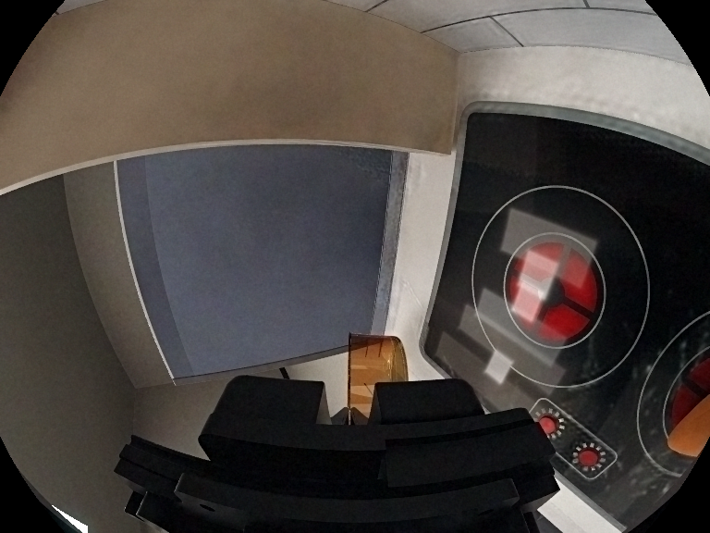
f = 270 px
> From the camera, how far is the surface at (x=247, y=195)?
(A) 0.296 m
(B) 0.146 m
A
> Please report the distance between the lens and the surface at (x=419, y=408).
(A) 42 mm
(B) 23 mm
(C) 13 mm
A
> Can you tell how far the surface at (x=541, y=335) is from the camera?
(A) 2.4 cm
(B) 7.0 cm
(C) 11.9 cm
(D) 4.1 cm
C
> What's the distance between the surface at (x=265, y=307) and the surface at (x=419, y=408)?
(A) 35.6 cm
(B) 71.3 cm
A
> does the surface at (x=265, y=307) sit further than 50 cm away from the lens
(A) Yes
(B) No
B
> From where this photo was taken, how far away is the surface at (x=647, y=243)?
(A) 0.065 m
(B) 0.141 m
A
